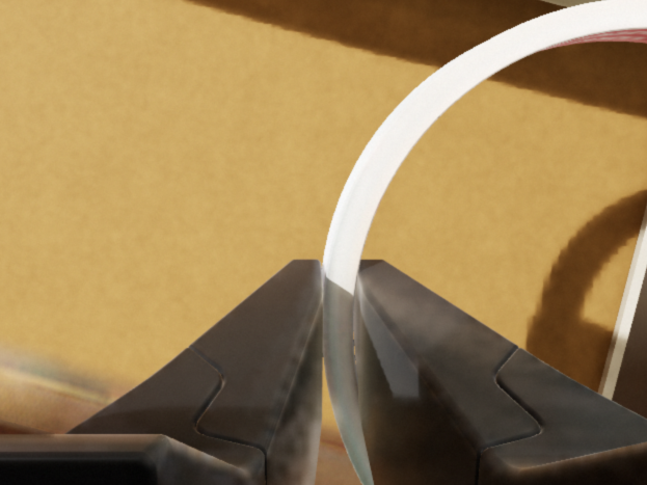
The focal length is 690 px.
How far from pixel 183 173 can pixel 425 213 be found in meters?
0.072

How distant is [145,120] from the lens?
0.200 meters

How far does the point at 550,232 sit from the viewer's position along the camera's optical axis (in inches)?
8.12

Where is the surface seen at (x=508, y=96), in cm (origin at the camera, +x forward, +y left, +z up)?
(20.0, -5.4, 4.3)

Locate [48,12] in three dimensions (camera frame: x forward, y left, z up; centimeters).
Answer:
(19.5, 8.1, 6.8)

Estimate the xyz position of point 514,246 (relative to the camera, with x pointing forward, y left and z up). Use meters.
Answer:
(0.207, -0.056, 0.000)

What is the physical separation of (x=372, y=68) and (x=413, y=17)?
0.019m

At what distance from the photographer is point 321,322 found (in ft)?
0.274

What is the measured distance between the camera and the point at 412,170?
20.3 centimetres

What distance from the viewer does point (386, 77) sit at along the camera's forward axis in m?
0.199

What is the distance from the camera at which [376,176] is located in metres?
0.089

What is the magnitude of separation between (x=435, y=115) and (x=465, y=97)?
0.388 feet

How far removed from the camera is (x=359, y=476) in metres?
0.095

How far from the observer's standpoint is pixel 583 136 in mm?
202

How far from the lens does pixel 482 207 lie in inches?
8.07
